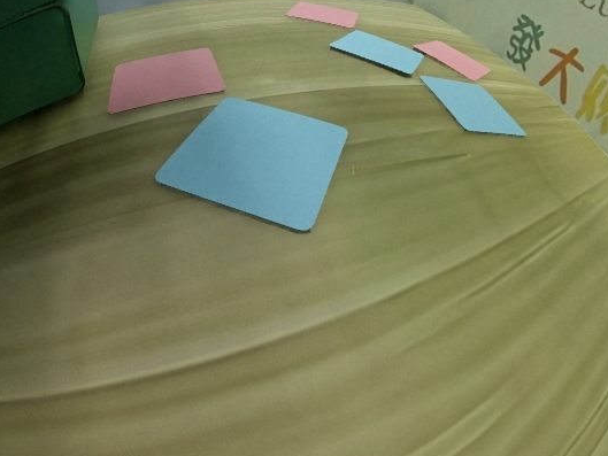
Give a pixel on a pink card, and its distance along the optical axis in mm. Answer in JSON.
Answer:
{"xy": [201, 80], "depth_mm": 191}

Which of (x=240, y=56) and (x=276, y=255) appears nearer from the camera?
(x=276, y=255)

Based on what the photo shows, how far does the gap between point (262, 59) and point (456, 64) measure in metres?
0.206

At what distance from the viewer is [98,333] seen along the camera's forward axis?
95mm

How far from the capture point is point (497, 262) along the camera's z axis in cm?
13.6

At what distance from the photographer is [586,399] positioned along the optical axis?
3.73 inches

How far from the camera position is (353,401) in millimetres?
95

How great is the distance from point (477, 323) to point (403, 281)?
0.124ft

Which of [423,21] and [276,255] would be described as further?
[423,21]

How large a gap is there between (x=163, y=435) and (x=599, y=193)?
1.121 feet

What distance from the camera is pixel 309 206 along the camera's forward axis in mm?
138

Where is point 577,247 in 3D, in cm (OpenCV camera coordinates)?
(17.5, 1.3, 15.1)

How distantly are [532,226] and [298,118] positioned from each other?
153mm

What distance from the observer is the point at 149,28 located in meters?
0.254

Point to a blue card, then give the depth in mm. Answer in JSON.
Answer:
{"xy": [246, 140], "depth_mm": 159}

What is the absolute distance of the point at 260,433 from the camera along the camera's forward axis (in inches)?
3.35

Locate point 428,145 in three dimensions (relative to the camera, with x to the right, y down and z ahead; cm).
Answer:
(7.6, -5.1, 18.2)

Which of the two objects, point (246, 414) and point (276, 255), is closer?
point (246, 414)

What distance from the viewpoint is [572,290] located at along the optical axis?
132 millimetres
